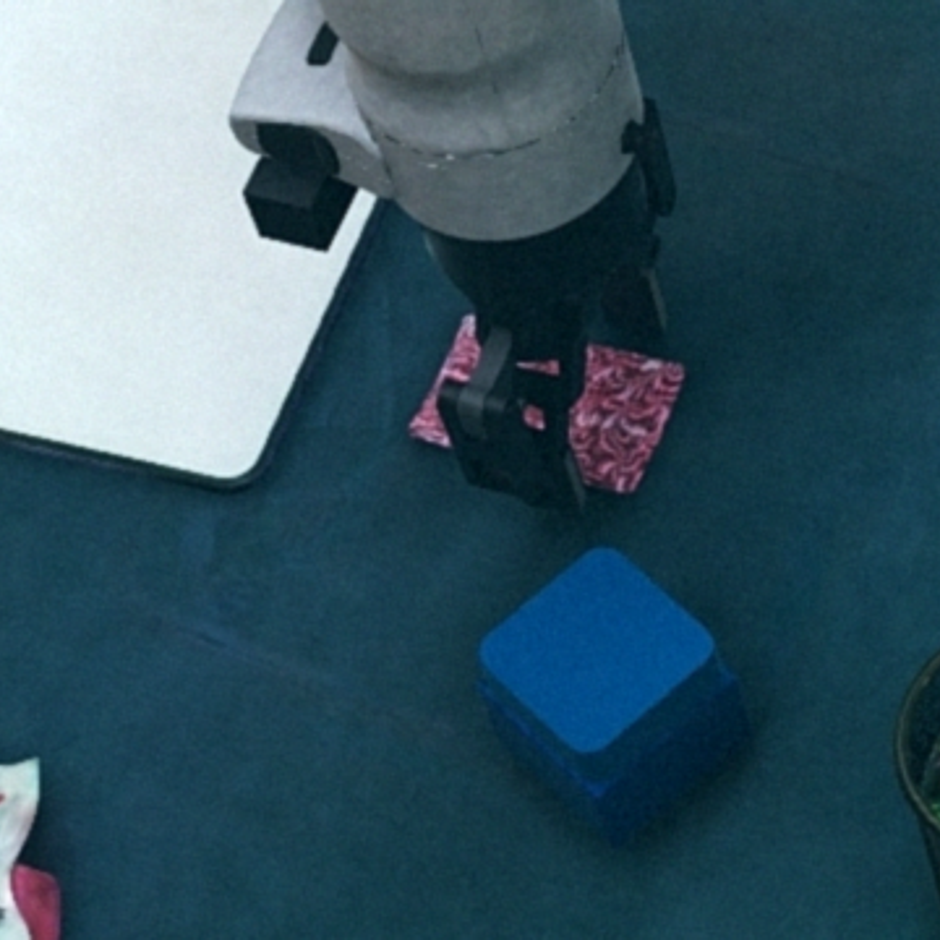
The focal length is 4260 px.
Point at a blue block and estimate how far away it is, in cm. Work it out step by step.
Position in the image: (578, 646)
Edge pixels: (530, 600), (688, 785)
Apparent span = sqrt((688 - 530)^2 + (785 - 600)^2) = 243 px
Real span ≈ 8.2 cm
Depth = focal length * real span / apparent span = 4260 * 8.2 / 243 = 143.8 cm
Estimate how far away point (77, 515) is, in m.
1.541
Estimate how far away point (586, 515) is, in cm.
149.1
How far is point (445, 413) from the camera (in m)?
1.406
